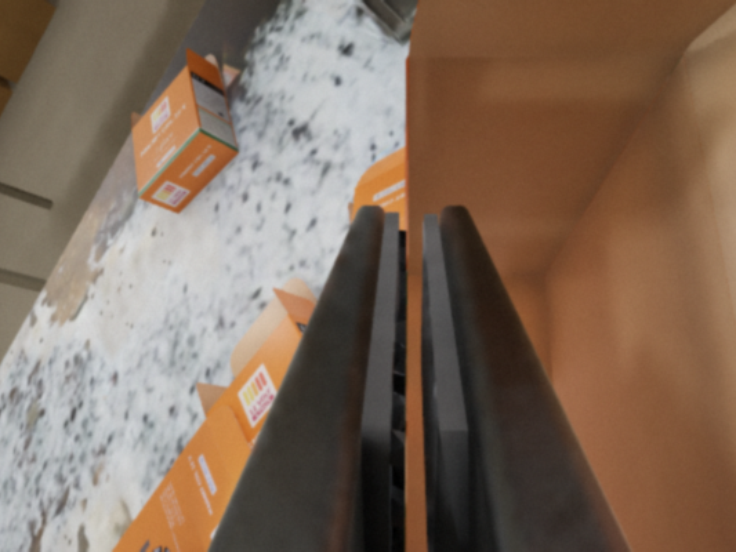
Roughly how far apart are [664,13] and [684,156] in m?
0.03

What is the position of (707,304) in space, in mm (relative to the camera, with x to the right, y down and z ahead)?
(51, 4, 88)

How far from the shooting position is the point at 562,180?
136 millimetres

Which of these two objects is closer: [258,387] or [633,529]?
[633,529]

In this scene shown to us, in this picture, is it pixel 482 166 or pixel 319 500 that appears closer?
pixel 319 500

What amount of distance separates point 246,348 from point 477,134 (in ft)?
1.35

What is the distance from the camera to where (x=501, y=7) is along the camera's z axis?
0.261 ft

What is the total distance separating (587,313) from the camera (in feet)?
0.48

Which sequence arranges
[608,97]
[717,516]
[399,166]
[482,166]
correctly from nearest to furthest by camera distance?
[717,516]
[608,97]
[482,166]
[399,166]

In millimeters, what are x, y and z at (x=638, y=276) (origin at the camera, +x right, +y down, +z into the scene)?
(53, 0, 115)

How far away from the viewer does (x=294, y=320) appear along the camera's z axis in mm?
410

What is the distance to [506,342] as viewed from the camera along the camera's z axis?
0.05m

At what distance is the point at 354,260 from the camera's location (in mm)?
66

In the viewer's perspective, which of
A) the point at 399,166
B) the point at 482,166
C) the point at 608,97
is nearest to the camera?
the point at 608,97

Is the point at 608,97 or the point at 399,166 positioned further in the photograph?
the point at 399,166

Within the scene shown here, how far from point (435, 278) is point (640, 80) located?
66 millimetres

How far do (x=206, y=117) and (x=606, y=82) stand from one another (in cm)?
54.2

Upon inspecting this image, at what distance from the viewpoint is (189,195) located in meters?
0.63

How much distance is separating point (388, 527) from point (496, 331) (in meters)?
0.02

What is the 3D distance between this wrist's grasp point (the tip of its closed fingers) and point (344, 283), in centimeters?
3.1

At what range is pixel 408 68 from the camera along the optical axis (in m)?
0.10

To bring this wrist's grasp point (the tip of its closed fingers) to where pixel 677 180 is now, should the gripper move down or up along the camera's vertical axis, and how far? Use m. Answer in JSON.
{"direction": "up", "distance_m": 0.018}

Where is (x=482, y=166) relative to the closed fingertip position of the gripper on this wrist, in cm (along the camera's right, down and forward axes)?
(1.9, -2.6, 4.1)

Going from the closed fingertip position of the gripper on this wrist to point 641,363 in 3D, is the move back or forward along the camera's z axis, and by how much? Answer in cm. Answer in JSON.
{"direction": "forward", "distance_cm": 2.3}

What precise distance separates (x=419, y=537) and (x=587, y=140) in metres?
0.12

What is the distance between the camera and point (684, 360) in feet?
0.31

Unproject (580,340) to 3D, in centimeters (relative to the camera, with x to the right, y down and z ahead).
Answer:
(5.6, 1.7, 15.4)
